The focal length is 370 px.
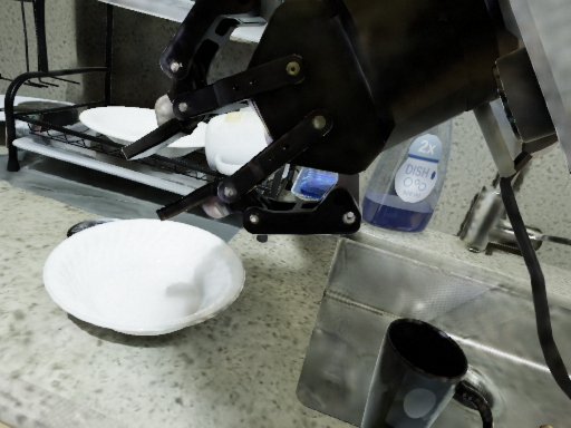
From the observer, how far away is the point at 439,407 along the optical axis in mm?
373

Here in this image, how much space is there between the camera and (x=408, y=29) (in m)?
0.129

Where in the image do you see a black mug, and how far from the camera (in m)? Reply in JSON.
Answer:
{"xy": [413, 382], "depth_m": 0.362}

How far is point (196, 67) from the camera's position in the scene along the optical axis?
0.187 meters

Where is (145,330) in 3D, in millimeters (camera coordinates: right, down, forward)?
(-107, 89, 281)

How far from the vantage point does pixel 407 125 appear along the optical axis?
0.501ft

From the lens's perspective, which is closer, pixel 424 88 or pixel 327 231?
pixel 424 88

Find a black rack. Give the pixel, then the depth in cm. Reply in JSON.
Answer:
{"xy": [65, 146], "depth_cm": 58.9}

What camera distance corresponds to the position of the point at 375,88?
13.9cm

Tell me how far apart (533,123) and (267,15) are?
12.6 centimetres

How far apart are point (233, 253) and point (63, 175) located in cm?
35.5

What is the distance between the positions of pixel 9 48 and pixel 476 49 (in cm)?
101.9

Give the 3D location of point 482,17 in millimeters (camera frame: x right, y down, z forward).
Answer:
(67, -67, 125)

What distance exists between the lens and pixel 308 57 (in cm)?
16.2

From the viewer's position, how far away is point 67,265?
33.8 cm

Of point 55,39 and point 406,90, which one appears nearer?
point 406,90

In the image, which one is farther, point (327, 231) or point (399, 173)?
point (399, 173)

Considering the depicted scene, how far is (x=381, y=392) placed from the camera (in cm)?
39.6

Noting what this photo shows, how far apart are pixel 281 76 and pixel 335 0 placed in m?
0.037
